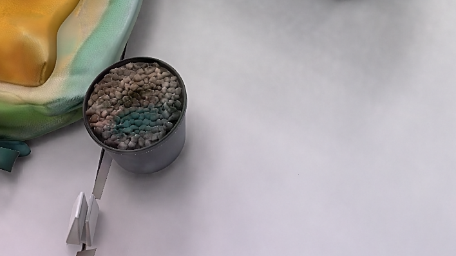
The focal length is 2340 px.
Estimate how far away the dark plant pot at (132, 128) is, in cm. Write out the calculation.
Actual span ≈ 12.4 cm
Opposite edges: (134, 57), (134, 173)
Span in the image = 173 - 57 = 116 px
Distance = focal length * actual span / span in the image = 2340 * 12.4 / 116 = 250.1 cm
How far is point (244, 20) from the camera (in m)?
2.515
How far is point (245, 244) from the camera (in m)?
2.388
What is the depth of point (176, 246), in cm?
239.0
